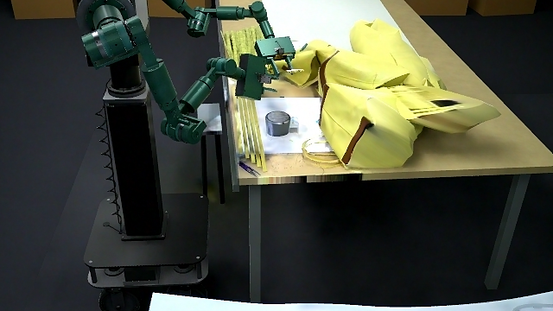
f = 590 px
Q1. the depth at the yellow bag @ (377, 133)?
A. 6.9 ft B. 3.7 ft C. 12.9 ft D. 1.9 ft
A1. A. 6.9 ft

Q2. Tell me the depth offset from pixel (174, 108) to pixel (498, 165).
A. 1.6 ft B. 1.0 ft
A2. A. 1.6 ft

Q3. Where along the depth axis is pixel (403, 68), counting from the camera?
A. 8.1 ft B. 4.3 ft C. 15.2 ft
A3. A. 8.1 ft

Q4. Estimate how far from the lens the yellow strap @ (238, 136) is.
A. 1.9 ft B. 7.7 ft C. 3.1 ft D. 4.9 ft
A4. B. 7.7 ft

Q5. Need the farther of pixel (370, 161) and pixel (54, 177) from the camera.
A. pixel (370, 161) B. pixel (54, 177)
A5. B. pixel (54, 177)

